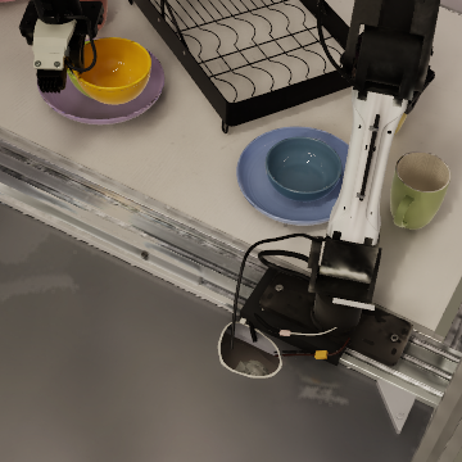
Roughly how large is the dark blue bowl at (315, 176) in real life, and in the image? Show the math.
Physical span ≈ 11.7 cm
Opposite edges: (265, 168), (342, 168)
Span in the image = 342 − 265 = 77 px
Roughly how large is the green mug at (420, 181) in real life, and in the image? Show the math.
Physical span ≈ 11.7 cm
Opposite edges: (409, 228), (428, 152)
Span in the image = √((428 − 409)² + (228 − 152)²) = 78 px
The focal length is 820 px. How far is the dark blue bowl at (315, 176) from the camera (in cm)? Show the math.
Distance from the camera = focal length × physical span ÷ span in the image = 820 × 11.7 ÷ 77 = 124.6 cm
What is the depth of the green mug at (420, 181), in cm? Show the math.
Distance from the camera = focal length × physical span ÷ span in the image = 820 × 11.7 ÷ 78 = 123.0 cm
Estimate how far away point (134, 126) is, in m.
1.32
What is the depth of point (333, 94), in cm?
142.7
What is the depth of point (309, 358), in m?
1.10
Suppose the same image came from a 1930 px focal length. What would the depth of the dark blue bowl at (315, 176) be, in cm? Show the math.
Distance from the camera = focal length × physical span ÷ span in the image = 1930 × 11.7 ÷ 77 = 293.3 cm
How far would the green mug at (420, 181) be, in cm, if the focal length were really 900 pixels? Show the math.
Distance from the camera = focal length × physical span ÷ span in the image = 900 × 11.7 ÷ 78 = 135.0 cm
